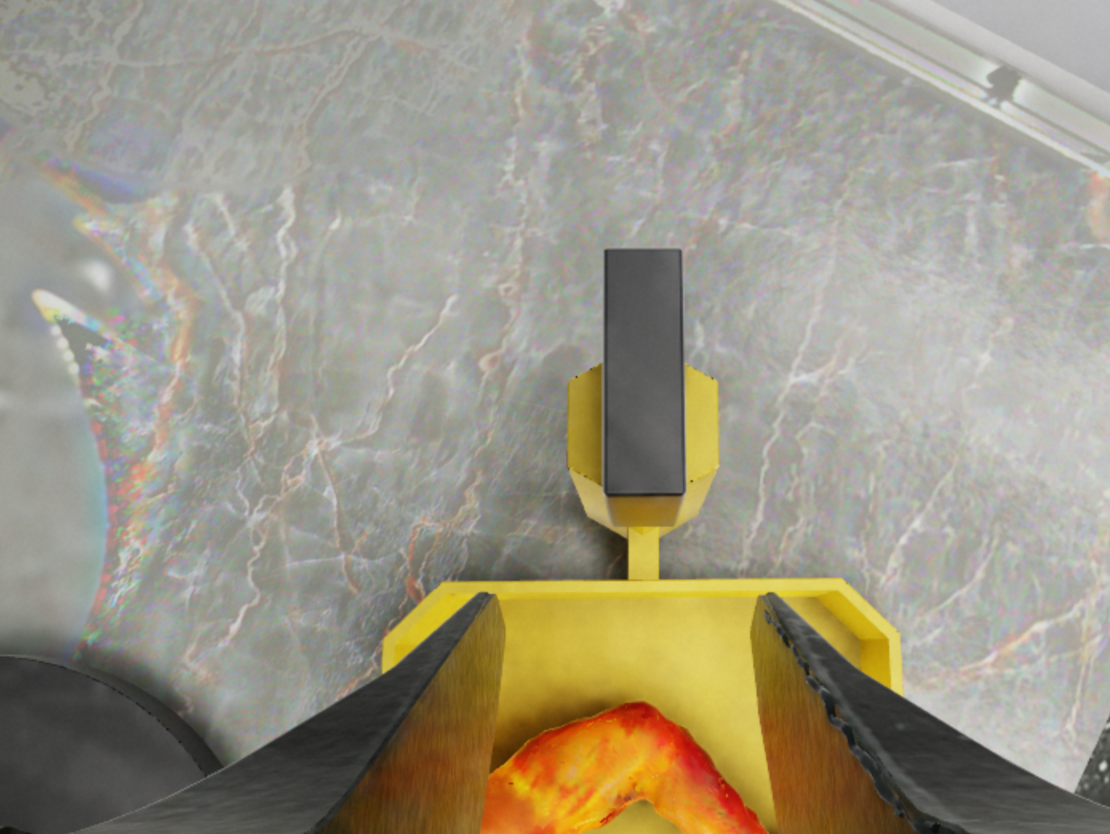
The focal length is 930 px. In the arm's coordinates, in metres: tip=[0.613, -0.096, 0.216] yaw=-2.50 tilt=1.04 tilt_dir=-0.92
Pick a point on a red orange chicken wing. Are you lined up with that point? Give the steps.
Red orange chicken wing: at (528, 813)
Going straight down, the gripper lands at: (631, 615)
Error right in the image ≈ -0.025 m
Error up in the image ≈ -0.049 m
Image right, in the arm's axes = (cos(yaw), sin(yaw)) = (cos(-2.50), sin(-2.50)) = (-0.801, -0.598)
Image up, in the arm's axes = (-sin(yaw), cos(yaw)) = (0.598, -0.801)
Move = error right * image right + error up * image up = -0.025 * (-0.801, -0.598) + (-0.049) * (0.598, -0.801) = (-0.009, 0.054) m
Target = tip + move = (0.613, -0.096) + (-0.009, 0.054) = (0.604, -0.042) m
Length of the move = sqrt((-0.009)^2 + 0.054^2) = 0.055 m
Lined up (within 0.02 m)? 0.055 >= 0.02, so no
